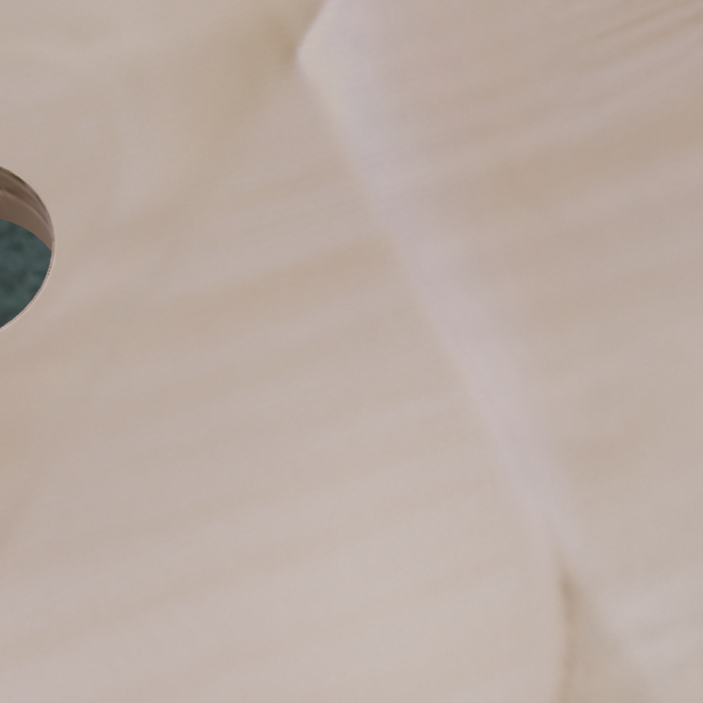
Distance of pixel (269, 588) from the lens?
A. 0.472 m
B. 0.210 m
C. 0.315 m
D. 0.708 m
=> C. 0.315 m
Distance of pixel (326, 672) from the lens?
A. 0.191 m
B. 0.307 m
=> B. 0.307 m
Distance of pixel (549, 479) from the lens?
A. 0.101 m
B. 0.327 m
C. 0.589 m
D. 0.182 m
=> B. 0.327 m
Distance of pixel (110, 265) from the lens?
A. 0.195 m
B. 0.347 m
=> B. 0.347 m
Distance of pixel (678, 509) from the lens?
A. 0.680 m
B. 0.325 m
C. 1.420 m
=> B. 0.325 m
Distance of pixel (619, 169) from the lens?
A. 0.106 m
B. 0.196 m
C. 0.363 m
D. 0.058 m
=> C. 0.363 m
